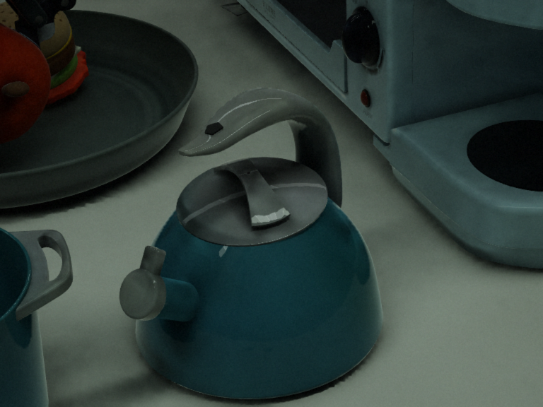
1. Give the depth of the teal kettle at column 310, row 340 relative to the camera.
Approx. 56.7 cm
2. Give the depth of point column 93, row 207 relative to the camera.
Approx. 73.6 cm
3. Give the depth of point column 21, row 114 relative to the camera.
Approx. 73.6 cm
